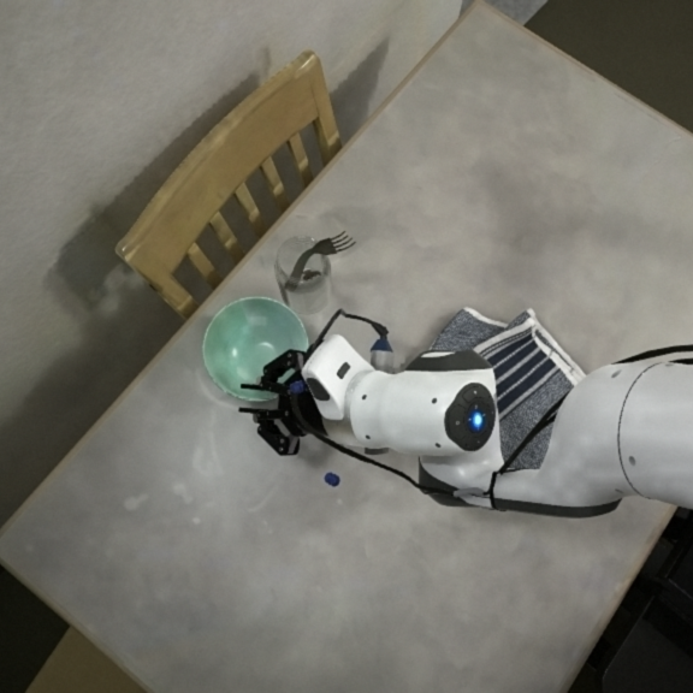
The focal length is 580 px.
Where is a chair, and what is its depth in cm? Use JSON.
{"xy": [230, 149], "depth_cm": 84.8}
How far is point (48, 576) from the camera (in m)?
0.799
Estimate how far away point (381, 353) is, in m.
0.742
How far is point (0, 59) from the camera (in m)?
0.582
